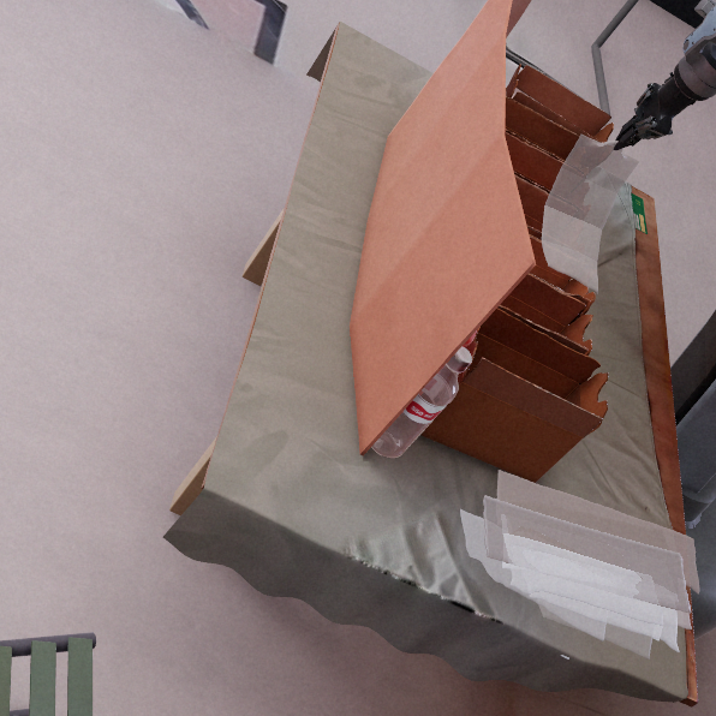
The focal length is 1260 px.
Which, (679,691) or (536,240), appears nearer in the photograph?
(679,691)

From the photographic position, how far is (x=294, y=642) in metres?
2.200

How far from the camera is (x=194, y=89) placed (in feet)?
9.820

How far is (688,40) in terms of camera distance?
1796mm

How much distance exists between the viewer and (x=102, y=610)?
2056 mm

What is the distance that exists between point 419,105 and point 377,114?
0.567ft

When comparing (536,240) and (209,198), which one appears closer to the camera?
(536,240)

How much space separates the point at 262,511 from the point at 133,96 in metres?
1.477

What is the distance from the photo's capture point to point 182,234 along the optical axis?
105.07 inches

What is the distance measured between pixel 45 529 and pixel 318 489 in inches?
22.69

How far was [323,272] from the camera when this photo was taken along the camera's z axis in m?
2.020

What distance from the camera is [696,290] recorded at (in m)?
3.592

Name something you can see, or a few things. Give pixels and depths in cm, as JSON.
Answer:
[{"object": "large cardboard backboard", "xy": [465, 179], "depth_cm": 175.0}, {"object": "translucent plastic sheet", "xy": [661, 570], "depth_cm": 195.8}, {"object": "brown cardboard box", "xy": [536, 308], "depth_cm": 200.4}]

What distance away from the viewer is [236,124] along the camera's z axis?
2992 mm

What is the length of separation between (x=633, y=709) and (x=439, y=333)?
1.146 metres

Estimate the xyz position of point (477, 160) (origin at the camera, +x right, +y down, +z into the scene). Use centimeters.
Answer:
(16.6, -27.4, 173.7)

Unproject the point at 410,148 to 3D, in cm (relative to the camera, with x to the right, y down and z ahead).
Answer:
(8.8, -35.4, 211.5)

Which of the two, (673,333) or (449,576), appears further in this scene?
(673,333)
